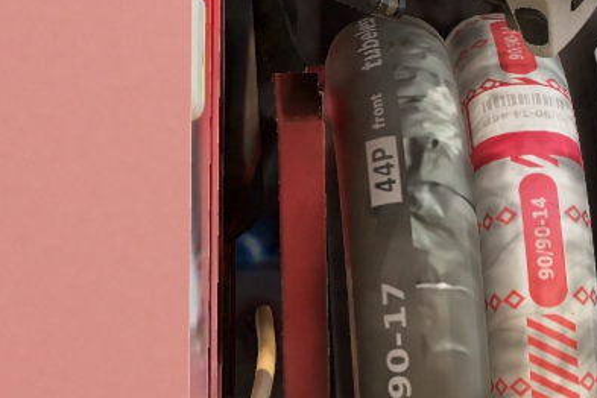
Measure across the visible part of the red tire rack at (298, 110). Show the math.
True span ~ 3.4 cm
Opposite edges: (279, 233), (326, 232)
Span in pixels = sqrt((326 - 279)**2 + (233 - 232)**2) = 47 px
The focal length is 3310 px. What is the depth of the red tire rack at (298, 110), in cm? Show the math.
Distance from the camera = focal length * true span / span in pixels = 3310 * 3.4 / 47 = 239.4 cm
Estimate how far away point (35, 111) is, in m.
1.60
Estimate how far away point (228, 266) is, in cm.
310.6
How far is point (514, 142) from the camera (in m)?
2.37
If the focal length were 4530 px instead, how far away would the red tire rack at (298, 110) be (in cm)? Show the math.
Distance from the camera = focal length * true span / span in pixels = 4530 * 3.4 / 47 = 327.7 cm
